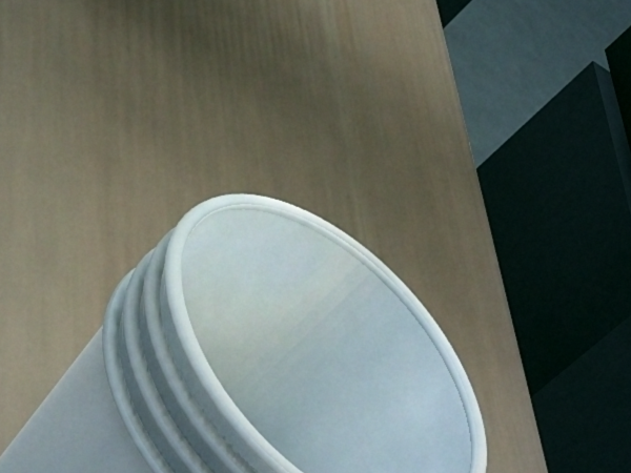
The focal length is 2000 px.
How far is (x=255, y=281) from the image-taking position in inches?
15.51

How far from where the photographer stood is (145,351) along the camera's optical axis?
0.347 m

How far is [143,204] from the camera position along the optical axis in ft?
1.761

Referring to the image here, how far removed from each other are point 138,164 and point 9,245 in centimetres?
6.8

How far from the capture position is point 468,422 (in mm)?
380

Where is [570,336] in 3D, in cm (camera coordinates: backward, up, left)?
(-74.0, -3.7, -9.4)

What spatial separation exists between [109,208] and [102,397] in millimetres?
176

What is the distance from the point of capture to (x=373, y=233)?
1.993 feet

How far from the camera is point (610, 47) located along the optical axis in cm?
82.8

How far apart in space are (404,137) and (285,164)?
0.073m

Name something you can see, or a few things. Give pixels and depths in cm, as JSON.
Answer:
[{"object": "white paper cups", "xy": [316, 402], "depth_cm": 40.4}]

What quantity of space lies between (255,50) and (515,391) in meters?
0.135

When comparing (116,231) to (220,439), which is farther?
(116,231)

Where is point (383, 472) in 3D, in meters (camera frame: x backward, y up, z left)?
(-0.392, -0.046, -0.013)

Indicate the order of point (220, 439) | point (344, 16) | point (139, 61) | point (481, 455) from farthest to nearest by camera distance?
1. point (344, 16)
2. point (139, 61)
3. point (481, 455)
4. point (220, 439)

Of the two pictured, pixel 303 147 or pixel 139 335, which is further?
pixel 303 147

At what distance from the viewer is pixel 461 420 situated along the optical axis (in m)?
0.382

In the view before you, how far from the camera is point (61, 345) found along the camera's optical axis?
477 mm
